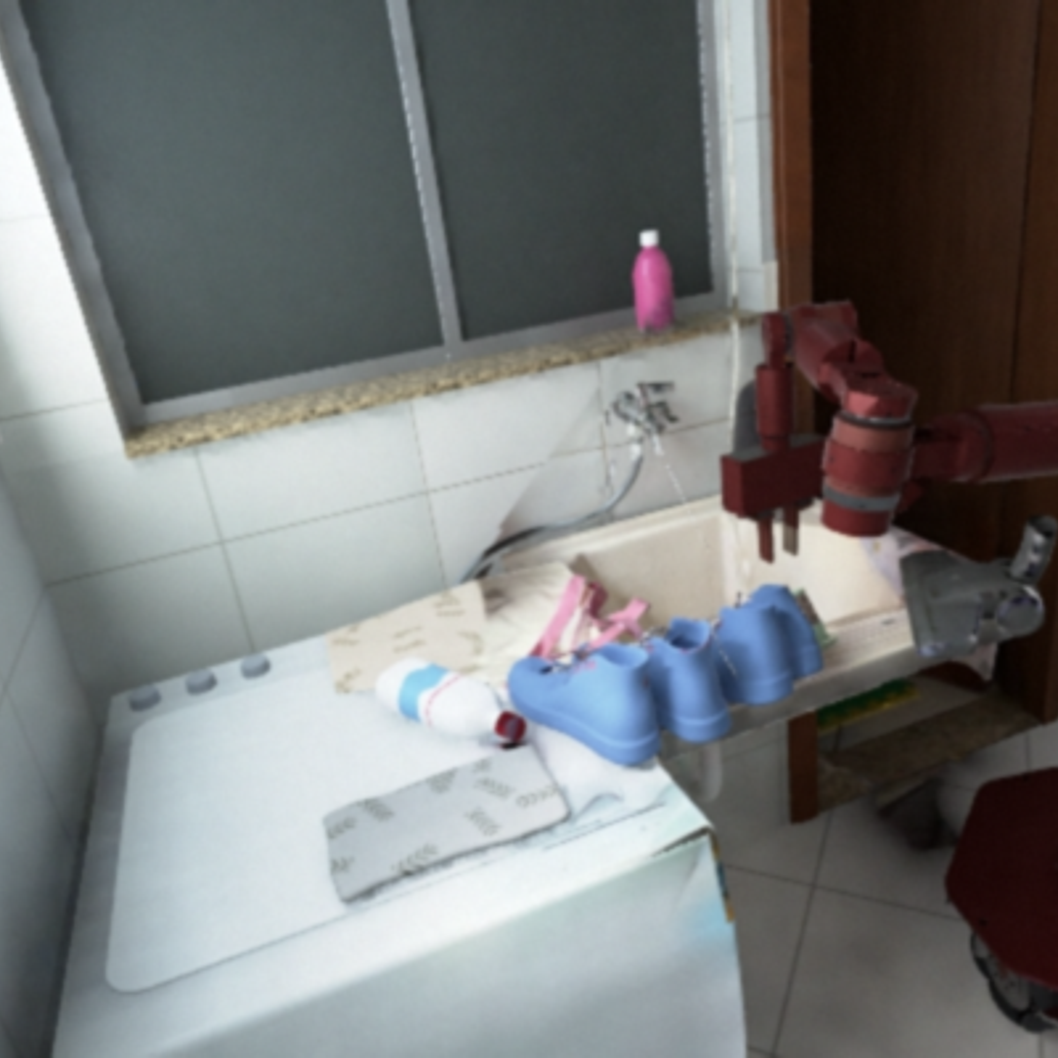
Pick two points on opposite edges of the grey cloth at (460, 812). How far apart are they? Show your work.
Actual span ≈ 25.3 cm
Edges: (328, 860), (555, 778)
Apparent span = √((555 − 328)² + (860 − 778)²) = 241 px
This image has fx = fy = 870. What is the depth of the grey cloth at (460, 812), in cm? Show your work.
Depth = focal length × actual span ÷ apparent span = 870 × 25.3 ÷ 241 = 91.3 cm
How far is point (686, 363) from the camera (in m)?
1.585
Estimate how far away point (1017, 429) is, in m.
0.831
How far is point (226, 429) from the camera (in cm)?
133.2
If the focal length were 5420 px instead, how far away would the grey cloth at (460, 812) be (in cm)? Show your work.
Depth = focal length × actual span ÷ apparent span = 5420 × 25.3 ÷ 241 = 569.0 cm
